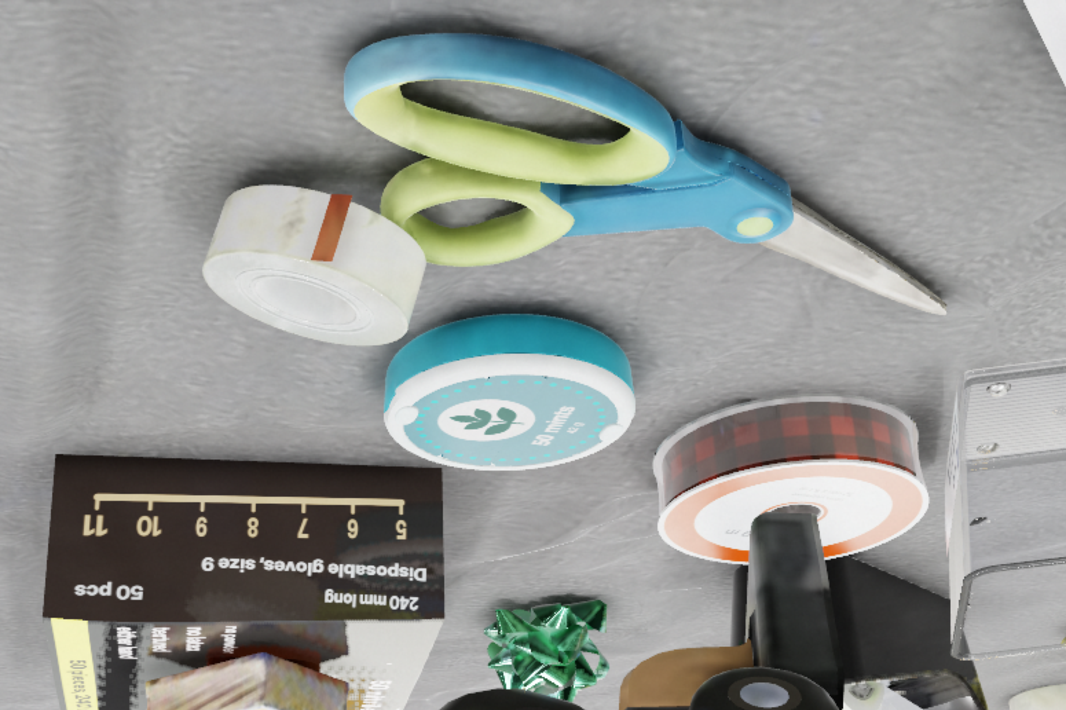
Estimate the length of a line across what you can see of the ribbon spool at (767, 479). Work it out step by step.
Real span ≈ 9.3 cm
Edges: (657, 488), (919, 468)
Apparent span = √((919 - 657)² + (488 - 468)²) = 263 px
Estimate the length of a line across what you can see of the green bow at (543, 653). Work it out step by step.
Real span ≈ 5.2 cm
Edges: (489, 658), (598, 649)
Apparent span = √((598 - 489)² + (658 - 649)²) = 109 px
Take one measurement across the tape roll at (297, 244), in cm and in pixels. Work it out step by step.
Real span ≈ 5.2 cm
Edges: (214, 233), (417, 292)
Apparent span = √((417 - 214)² + (292 - 233)²) = 211 px
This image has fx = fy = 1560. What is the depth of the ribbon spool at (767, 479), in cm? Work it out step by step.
Depth = focal length × real span / apparent span = 1560 × 9.3 / 263 = 55.2 cm
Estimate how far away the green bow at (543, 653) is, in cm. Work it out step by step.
Depth = focal length × real span / apparent span = 1560 × 5.2 / 109 = 74.4 cm
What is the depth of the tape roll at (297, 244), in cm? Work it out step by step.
Depth = focal length × real span / apparent span = 1560 × 5.2 / 211 = 38.4 cm
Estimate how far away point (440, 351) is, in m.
0.46
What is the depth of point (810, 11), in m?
0.36
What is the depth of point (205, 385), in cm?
49.2
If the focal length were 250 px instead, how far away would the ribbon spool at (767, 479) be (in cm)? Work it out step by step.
Depth = focal length × real span / apparent span = 250 × 9.3 / 263 = 8.8 cm
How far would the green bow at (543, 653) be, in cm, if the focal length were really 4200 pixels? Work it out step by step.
Depth = focal length × real span / apparent span = 4200 × 5.2 / 109 = 200.4 cm
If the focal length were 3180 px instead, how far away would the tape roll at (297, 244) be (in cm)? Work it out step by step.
Depth = focal length × real span / apparent span = 3180 × 5.2 / 211 = 78.4 cm
